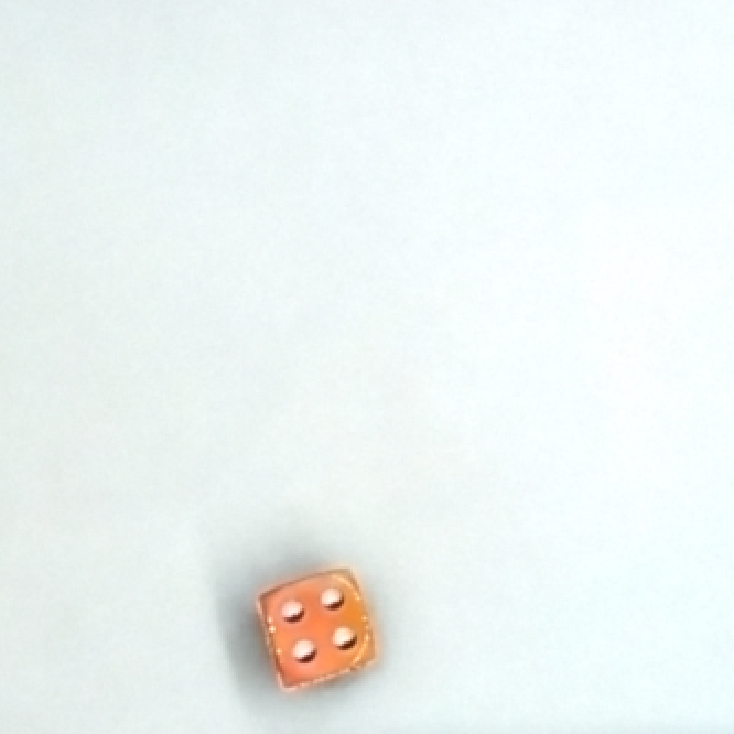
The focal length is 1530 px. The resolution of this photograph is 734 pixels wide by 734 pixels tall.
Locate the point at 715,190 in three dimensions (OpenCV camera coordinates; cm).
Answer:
(4.9, -2.5, 21.1)

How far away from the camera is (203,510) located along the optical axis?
0.195m

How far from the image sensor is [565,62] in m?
0.214

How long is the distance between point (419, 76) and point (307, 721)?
0.088 m

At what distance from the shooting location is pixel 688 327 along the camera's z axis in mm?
206

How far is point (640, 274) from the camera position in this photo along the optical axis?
20.7 cm

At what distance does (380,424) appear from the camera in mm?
199

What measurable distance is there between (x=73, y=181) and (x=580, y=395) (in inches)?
2.86

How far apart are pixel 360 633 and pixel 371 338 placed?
0.041 meters

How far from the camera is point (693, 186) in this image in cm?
21.1

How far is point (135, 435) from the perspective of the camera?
19.7 cm

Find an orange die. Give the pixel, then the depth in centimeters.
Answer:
[320,644], 18.0 centimeters

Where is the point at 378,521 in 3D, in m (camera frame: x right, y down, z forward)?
(0.002, 0.020, 0.196)

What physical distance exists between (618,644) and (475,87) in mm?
79

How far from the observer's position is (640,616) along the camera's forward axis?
7.72 inches
